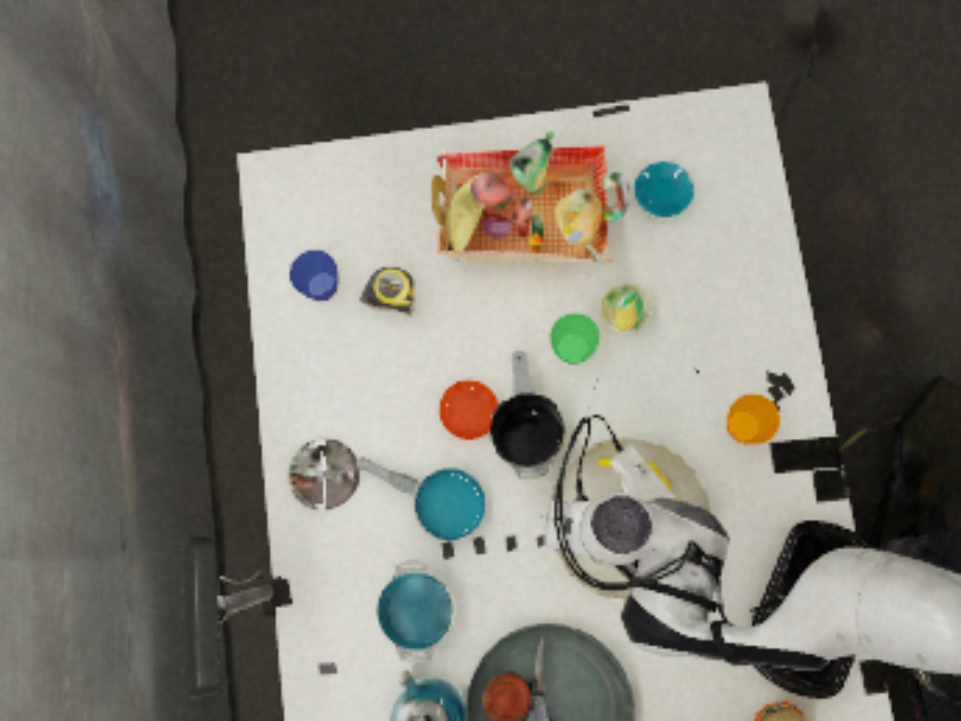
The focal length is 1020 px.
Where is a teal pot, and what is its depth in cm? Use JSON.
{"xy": [410, 622], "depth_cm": 158.5}
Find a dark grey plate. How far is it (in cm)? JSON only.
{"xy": [586, 702], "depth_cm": 154.2}
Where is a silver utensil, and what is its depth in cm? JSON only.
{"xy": [327, 460], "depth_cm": 163.4}
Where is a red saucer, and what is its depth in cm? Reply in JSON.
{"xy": [458, 416], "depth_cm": 164.5}
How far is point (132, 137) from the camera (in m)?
2.169
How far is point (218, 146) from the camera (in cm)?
259.7
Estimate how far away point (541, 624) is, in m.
1.538
